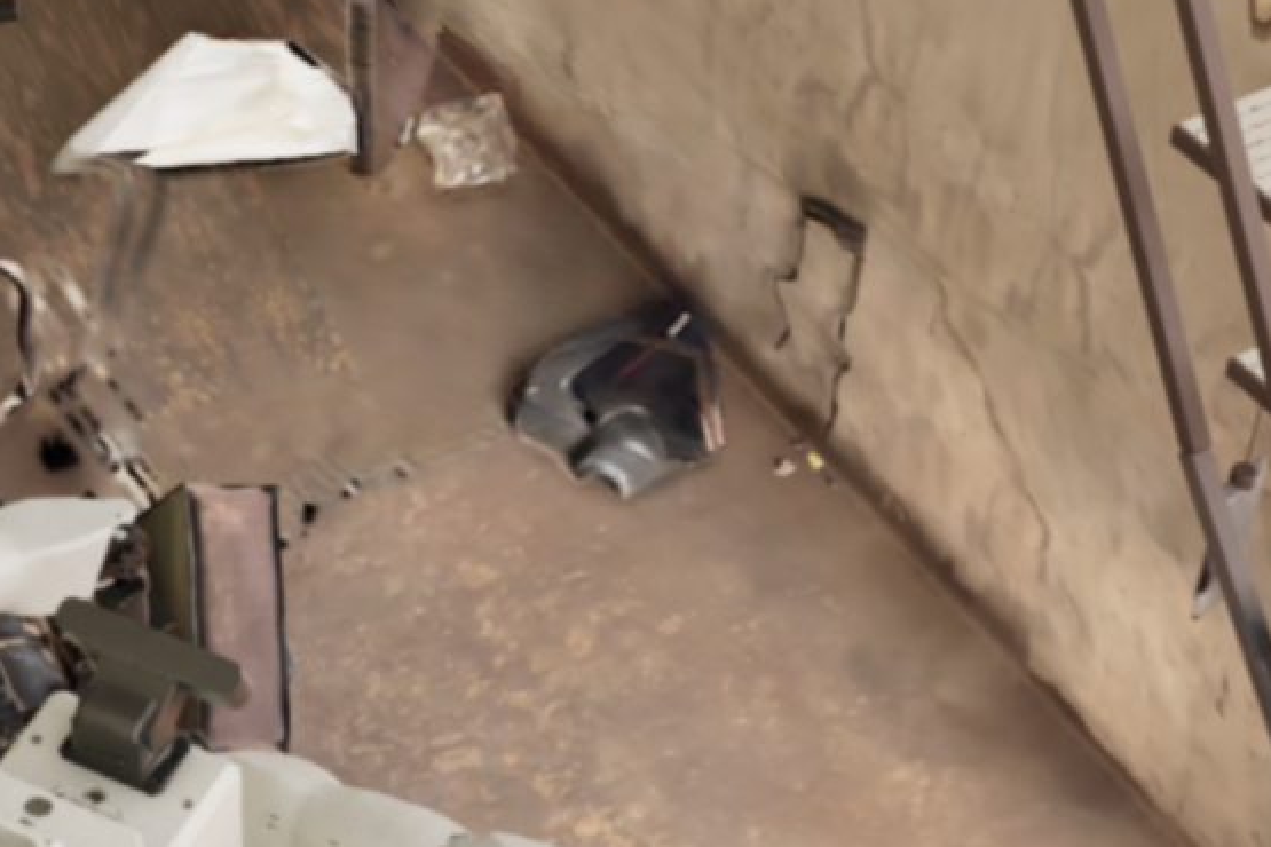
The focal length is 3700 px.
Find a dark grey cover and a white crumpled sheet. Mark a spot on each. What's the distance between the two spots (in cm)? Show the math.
Dark grey cover: at (640, 417), depth ≈ 550.3 cm
White crumpled sheet: at (175, 122), depth ≈ 583.4 cm
Gap across the image ≈ 82.5 cm
Depth gap = 583.4 - 550.3 = 33.1 cm
Total distance = √(gap across the image² + depth gap²) = √(82.5² + 33.1²) = 88.9 cm
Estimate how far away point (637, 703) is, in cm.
518.7
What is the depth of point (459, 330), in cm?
574.8
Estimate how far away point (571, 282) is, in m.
5.820
